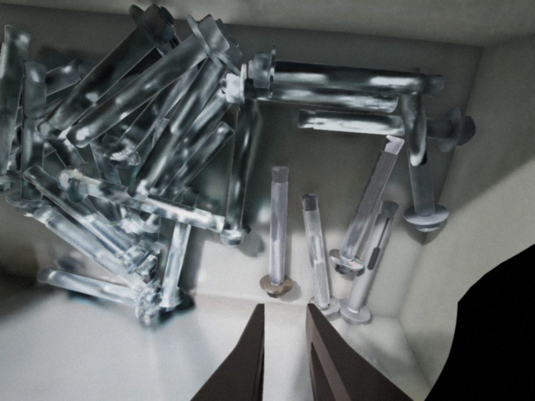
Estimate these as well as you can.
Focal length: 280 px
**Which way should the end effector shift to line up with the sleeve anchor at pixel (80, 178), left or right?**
left

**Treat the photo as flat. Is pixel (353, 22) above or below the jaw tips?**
above

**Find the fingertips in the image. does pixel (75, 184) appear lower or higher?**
higher

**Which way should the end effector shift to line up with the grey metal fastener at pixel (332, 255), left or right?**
right

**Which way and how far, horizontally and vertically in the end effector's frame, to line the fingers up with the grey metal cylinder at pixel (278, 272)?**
0.1 centimeters to the left, 1.9 centimeters down

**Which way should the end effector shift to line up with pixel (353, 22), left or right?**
right

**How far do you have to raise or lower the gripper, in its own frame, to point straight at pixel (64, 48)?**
11.0 centimeters up

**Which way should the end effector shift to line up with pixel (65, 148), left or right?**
left

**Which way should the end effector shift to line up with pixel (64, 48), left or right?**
left

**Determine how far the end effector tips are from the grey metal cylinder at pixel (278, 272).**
5.6 centimeters

